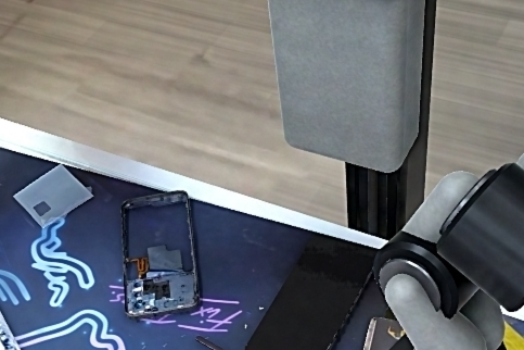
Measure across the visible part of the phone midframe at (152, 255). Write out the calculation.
Real size ≈ 7.7 cm
Opposite edges: (122, 258), (195, 251)
Apparent size = √((195 - 122)² + (258 - 251)²) = 73 px
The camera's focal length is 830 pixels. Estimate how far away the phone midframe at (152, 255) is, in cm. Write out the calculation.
Depth = focal length · real size / apparent size = 830 · 7.7 / 73 = 87.5 cm
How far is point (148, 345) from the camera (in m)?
0.81
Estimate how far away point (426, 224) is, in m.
0.47
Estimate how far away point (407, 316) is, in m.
0.48
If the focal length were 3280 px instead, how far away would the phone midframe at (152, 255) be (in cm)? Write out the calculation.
Depth = focal length · real size / apparent size = 3280 · 7.7 / 73 = 346.0 cm
